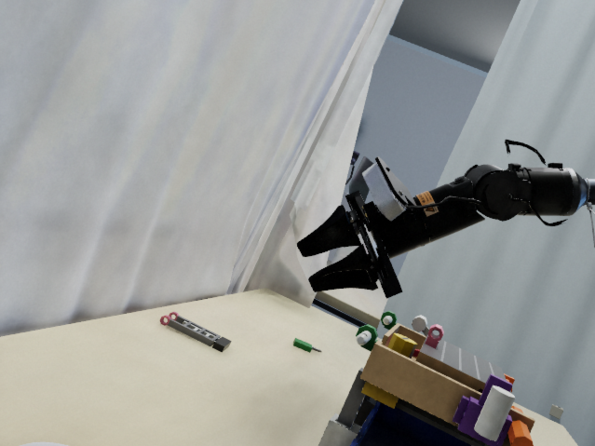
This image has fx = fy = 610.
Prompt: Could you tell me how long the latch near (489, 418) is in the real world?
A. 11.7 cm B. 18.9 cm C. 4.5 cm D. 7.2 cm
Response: C. 4.5 cm

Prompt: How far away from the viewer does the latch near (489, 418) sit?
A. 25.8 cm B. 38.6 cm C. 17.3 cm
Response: B. 38.6 cm

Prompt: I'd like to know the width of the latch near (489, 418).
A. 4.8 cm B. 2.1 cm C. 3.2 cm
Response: C. 3.2 cm

